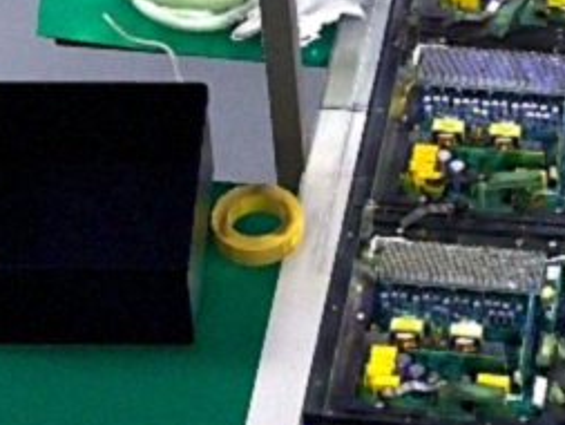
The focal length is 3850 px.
The black crate near (43, 235) appears at a camera distance of 4.23 meters.
Going straight from point (353, 124) to the black crate near (43, 235) covers 0.38 meters.
Along the camera's viewing axis, point (403, 88) is 4.38 meters out.
